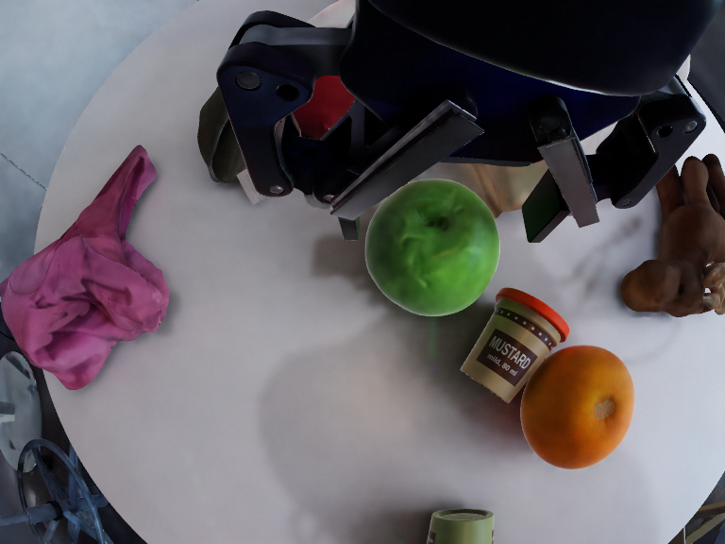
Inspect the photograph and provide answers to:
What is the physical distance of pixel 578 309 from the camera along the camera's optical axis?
0.210 metres

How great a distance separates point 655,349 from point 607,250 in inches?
3.67

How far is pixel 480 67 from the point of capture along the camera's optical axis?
0.207ft

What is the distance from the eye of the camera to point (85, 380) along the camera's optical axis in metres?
0.201

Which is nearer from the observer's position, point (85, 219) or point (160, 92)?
point (85, 219)

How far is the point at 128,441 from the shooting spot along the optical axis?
0.192 m

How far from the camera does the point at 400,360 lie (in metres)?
0.207

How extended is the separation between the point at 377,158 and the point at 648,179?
0.326 feet

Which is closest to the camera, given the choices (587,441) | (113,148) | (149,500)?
(587,441)

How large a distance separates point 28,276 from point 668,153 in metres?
0.366

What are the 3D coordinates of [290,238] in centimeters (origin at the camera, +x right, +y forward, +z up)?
(-5.2, 23.9, 2.4)

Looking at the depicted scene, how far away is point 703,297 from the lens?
157mm

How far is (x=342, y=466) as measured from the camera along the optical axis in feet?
0.611

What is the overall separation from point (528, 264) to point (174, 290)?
10.48 inches

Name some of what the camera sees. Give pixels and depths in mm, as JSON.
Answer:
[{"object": "green toy fruit", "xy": [458, 256], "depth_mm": 154}, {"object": "beige cup", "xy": [515, 338], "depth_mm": 165}, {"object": "orange", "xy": [564, 430], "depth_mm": 138}, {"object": "pink cloth", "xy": [58, 314], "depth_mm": 171}]

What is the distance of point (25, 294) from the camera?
14.9 cm

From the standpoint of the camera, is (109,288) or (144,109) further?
(144,109)

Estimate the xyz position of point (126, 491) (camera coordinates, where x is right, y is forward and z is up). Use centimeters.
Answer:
(-18.6, 17.8, -17.3)
